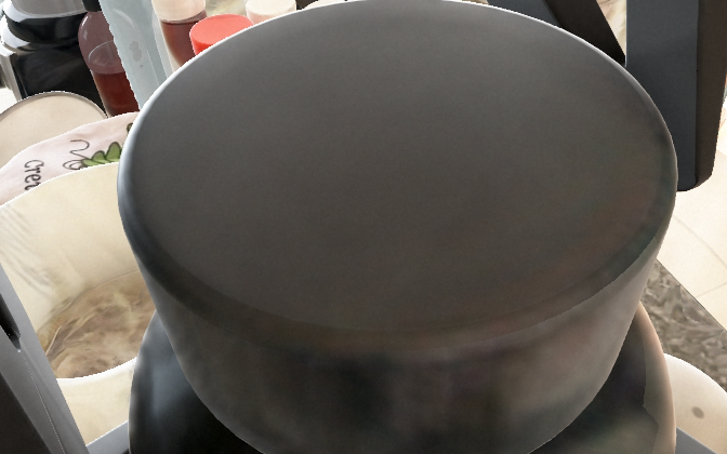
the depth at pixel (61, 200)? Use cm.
Along the camera's viewing axis, pixel (61, 200) is 48.6 cm out.
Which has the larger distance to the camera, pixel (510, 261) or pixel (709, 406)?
Of pixel (510, 261) and pixel (709, 406), the more distant from the viewpoint is pixel (709, 406).
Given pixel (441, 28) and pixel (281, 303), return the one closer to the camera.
Of pixel (441, 28) and pixel (281, 303), the camera is closer to pixel (281, 303).
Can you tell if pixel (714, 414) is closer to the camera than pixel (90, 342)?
Yes
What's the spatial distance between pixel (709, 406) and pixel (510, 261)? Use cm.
Pixel (709, 406) and pixel (510, 261) are 26.2 cm apart.
